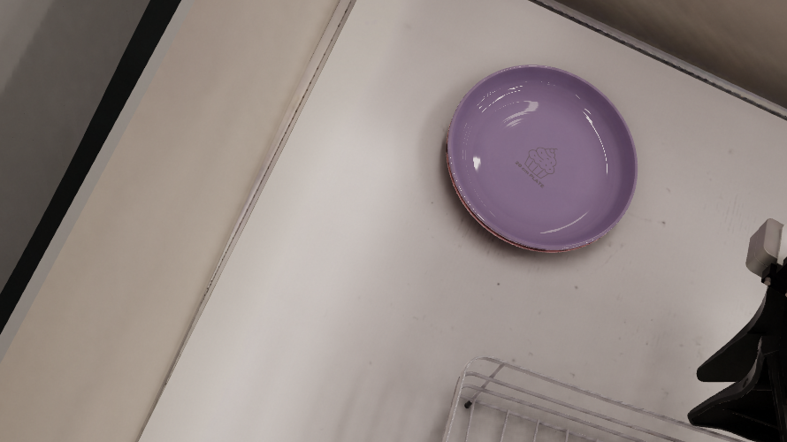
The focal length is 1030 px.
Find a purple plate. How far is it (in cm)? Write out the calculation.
Location: (548, 164)
Endpoints: (472, 87), (612, 227)
Apparent size = sqrt((612 - 472)^2 + (227 - 87)^2) = 198 px
Actual size: about 19.9 cm
Distance from the camera = focal length * actual size / apparent size = 1030 * 19.9 / 198 = 103.5 cm
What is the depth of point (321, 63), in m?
1.077
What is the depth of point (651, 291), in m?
1.046
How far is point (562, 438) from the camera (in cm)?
97.8
